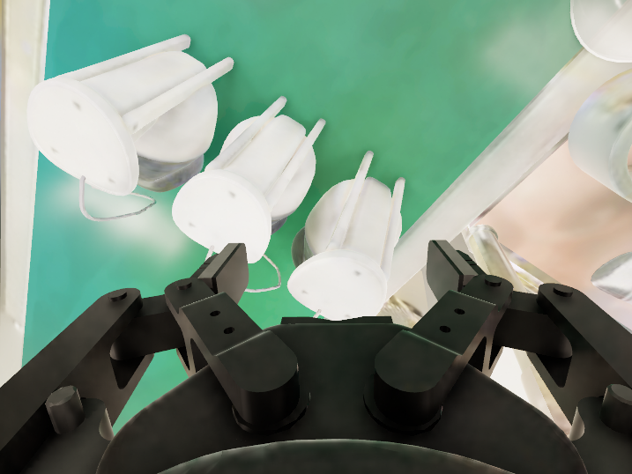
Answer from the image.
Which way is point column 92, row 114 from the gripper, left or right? The answer is left.
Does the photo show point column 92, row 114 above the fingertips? Yes.
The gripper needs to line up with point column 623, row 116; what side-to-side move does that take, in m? About 0.206 m right, I think.
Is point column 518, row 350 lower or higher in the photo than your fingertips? Point column 518, row 350 is lower in the photo.
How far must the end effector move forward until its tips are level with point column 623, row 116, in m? I'd say 0.098 m.
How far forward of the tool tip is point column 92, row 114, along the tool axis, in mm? Looks like 49 mm.
